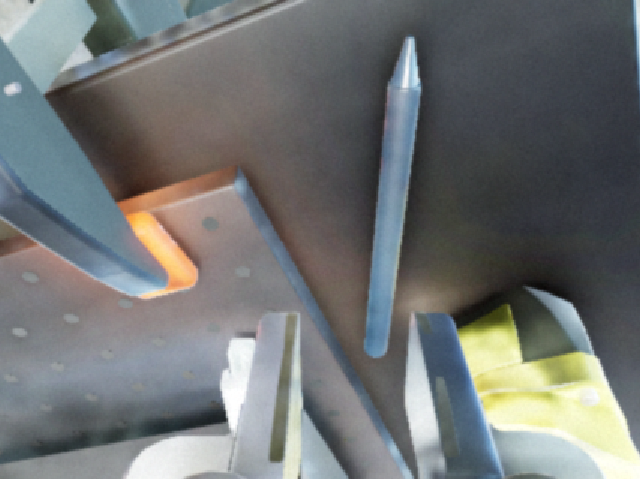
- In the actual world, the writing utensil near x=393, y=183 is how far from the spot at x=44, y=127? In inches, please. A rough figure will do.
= 4
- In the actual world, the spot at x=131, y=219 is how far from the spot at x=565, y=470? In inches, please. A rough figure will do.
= 7
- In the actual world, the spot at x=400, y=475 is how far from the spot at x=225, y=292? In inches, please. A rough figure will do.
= 6
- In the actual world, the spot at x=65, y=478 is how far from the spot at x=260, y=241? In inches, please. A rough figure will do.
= 6
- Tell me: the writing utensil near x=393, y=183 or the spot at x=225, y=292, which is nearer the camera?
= writing utensil near x=393, y=183
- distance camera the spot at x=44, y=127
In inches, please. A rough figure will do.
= 7
